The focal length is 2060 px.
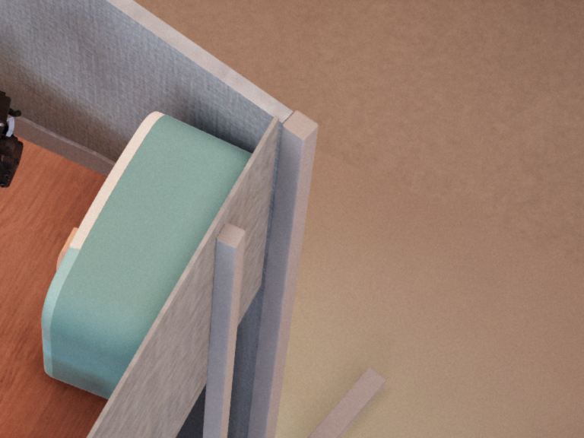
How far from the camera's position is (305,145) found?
1.757m

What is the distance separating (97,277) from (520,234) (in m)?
1.160

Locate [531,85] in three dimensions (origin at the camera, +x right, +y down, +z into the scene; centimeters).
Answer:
(33.7, -18.8, 290.1)

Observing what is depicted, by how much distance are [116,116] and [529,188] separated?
99.0 cm

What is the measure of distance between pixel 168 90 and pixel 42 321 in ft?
0.844

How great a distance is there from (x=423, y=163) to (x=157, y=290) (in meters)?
1.156

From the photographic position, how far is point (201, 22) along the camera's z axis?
291.9 centimetres

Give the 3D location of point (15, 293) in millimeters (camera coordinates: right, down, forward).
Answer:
(-251, 68, 1875)

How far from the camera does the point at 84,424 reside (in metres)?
1.814

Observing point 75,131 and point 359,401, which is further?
point 359,401

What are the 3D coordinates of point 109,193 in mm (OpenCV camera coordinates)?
(-156, -22, 1758)

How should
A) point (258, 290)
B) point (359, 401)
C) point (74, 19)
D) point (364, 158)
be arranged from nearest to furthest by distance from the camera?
1. point (74, 19)
2. point (258, 290)
3. point (359, 401)
4. point (364, 158)

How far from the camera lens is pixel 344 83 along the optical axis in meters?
2.883

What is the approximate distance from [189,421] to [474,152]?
30.15 inches

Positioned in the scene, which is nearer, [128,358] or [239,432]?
[128,358]

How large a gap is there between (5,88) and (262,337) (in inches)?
14.22

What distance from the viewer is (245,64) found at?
2.888m

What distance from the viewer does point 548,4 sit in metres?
2.975

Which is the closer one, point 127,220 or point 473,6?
point 127,220

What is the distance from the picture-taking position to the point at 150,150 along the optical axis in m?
1.783

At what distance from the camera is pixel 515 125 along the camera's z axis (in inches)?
112.80

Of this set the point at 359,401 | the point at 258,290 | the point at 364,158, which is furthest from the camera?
the point at 364,158

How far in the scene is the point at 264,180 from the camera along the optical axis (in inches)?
71.03
